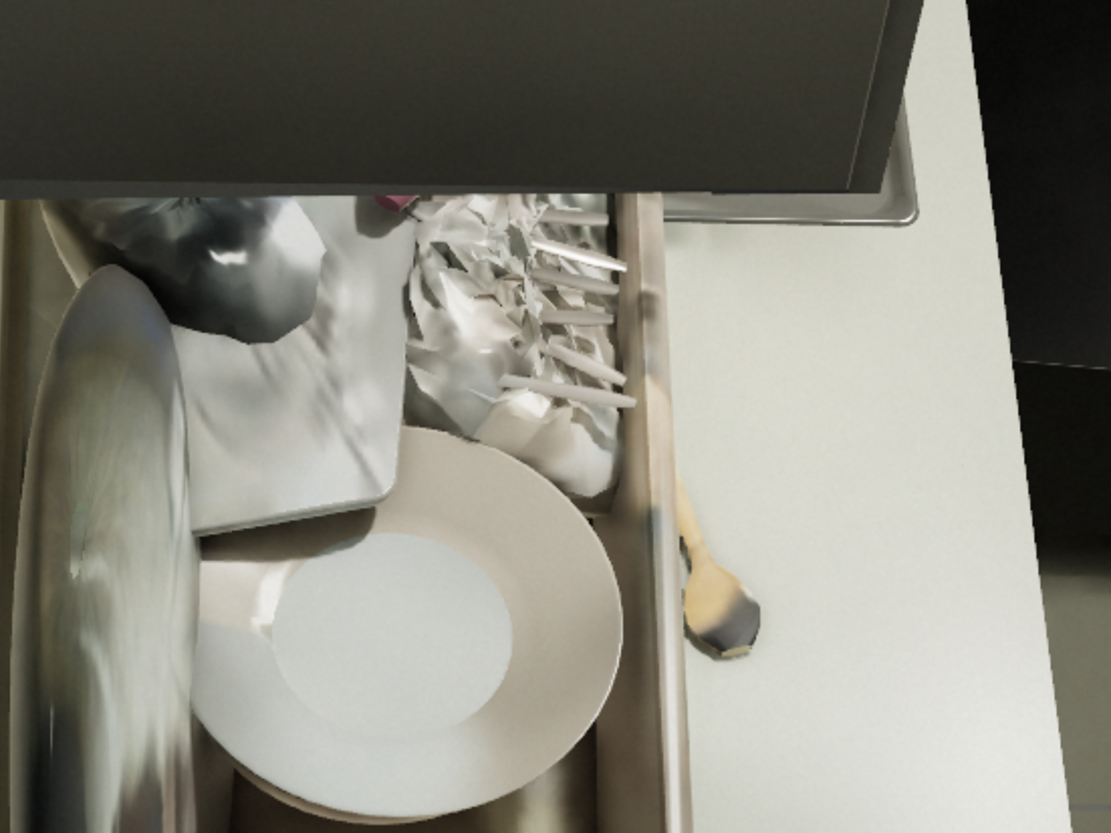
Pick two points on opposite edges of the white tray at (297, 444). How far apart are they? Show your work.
Real size: about 11.7 cm
Edges: (179, 366), (407, 366)
Size in pixels = 407 - 179 = 228 px
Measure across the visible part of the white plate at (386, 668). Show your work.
Real size: about 22.3 cm
Edges: (217, 740), (594, 533)
Size in pixels = sqrt((594 - 217)^2 + (740 - 533)^2) = 430 px
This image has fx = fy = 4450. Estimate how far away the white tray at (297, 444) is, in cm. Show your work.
Depth = focal length * real size / size in pixels = 4450 * 11.7 / 228 = 228.4 cm
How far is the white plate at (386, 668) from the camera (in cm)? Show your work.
Depth = focal length * real size / size in pixels = 4450 * 22.3 / 430 = 230.8 cm
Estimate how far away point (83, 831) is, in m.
1.98
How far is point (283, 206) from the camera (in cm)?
230.0
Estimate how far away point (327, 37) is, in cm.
156.1
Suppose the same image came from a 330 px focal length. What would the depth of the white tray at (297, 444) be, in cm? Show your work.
Depth = focal length * real size / size in pixels = 330 * 11.7 / 228 = 16.9 cm
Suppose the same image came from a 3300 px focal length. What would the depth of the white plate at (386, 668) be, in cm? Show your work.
Depth = focal length * real size / size in pixels = 3300 * 22.3 / 430 = 171.1 cm
